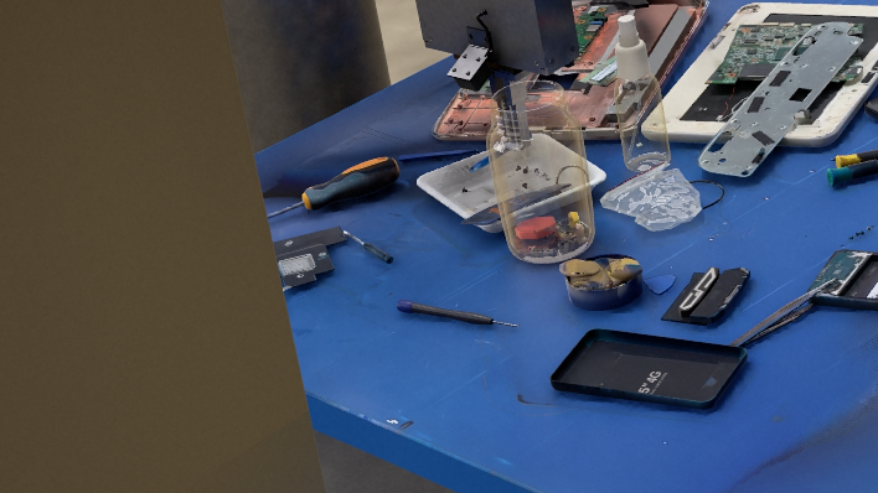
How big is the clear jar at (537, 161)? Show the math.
Real span ≈ 15.1 cm
Edge pixels: (524, 82), (554, 262)
Span in pixels = sqrt((554 - 524)^2 + (262 - 82)^2) = 182 px
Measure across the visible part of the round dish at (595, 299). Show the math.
Real span ≈ 6.0 cm
Edge pixels: (568, 293), (642, 292)
Span in pixels = sqrt((642 - 568)^2 + (293 - 292)^2) = 74 px
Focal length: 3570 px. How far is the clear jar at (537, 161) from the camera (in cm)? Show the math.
Depth = focal length * real span / span in pixels = 3570 * 15.1 / 182 = 296.2 cm
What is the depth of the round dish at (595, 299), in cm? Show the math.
Depth = focal length * real span / span in pixels = 3570 * 6.0 / 74 = 289.5 cm
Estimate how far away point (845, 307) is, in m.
2.818
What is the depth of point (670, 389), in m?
2.741
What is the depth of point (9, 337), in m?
1.889
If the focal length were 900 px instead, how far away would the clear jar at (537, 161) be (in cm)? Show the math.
Depth = focal length * real span / span in pixels = 900 * 15.1 / 182 = 74.7 cm
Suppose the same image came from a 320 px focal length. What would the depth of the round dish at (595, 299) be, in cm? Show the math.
Depth = focal length * real span / span in pixels = 320 * 6.0 / 74 = 25.9 cm
